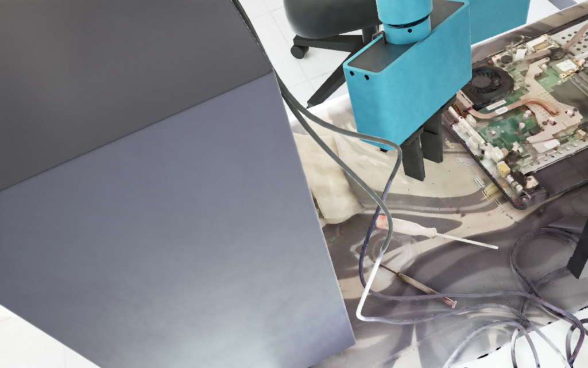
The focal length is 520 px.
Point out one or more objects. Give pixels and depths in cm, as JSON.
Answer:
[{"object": "screwdriver", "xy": [410, 282], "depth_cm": 56.0}, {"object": "dark cable", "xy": [529, 283], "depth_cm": 52.9}]

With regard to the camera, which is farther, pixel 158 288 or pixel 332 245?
pixel 332 245

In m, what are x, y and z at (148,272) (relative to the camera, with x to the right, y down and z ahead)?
(-0.087, 0.053, 0.312)

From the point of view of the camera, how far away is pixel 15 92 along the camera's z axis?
0.893ft

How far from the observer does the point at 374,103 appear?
464 millimetres

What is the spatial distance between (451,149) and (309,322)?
0.327m

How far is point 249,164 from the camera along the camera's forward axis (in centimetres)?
27.8

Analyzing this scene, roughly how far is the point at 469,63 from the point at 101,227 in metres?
0.409

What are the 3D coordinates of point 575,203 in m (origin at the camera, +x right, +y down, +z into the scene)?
(0.315, 0.022, 0.582)

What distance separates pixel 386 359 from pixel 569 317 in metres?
0.181

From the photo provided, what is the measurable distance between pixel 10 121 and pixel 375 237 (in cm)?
43.2

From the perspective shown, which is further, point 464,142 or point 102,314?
point 464,142

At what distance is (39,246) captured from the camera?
26.3cm

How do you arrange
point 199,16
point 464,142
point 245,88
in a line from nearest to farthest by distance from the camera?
point 245,88, point 199,16, point 464,142

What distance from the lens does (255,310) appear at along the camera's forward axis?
0.396 m

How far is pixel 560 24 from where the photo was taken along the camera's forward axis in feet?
2.472

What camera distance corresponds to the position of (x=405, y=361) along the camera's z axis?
20.40 inches

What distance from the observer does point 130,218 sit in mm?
273
